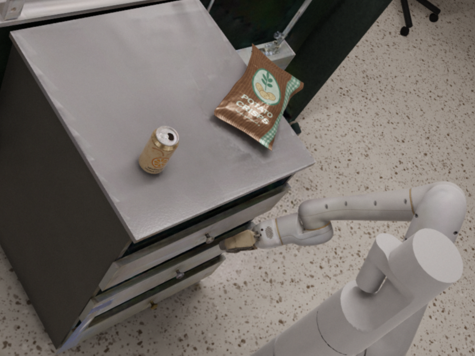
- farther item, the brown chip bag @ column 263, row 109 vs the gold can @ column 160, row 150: The brown chip bag
